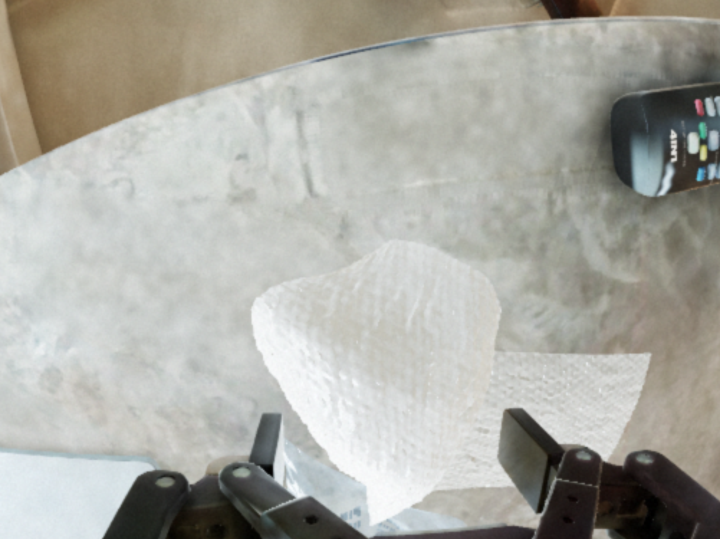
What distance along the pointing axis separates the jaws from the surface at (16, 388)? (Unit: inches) 1.5 inches in the pointing direction.
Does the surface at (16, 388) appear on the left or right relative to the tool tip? My answer: left.
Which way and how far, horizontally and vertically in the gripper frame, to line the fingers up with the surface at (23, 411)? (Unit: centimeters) Move 17.9 centimeters left and 1.6 centimeters down.
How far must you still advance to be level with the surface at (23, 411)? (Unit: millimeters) The surface at (23, 411): 40 millimeters.
